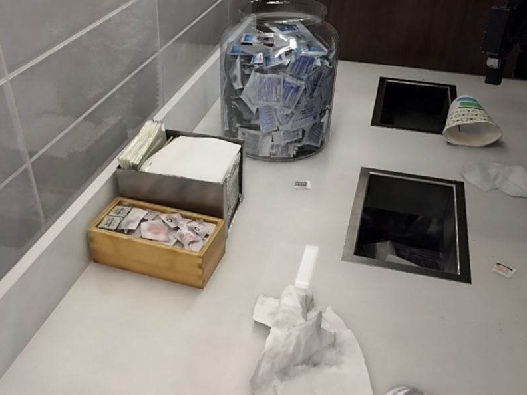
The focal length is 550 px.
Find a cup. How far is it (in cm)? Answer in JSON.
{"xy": [474, 131], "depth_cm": 116.0}
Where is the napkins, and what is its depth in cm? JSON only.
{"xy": [133, 153], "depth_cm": 82.6}
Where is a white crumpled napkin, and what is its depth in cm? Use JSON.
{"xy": [327, 360], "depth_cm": 66.3}
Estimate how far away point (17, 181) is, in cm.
63.7
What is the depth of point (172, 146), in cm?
87.9
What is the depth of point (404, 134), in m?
1.16
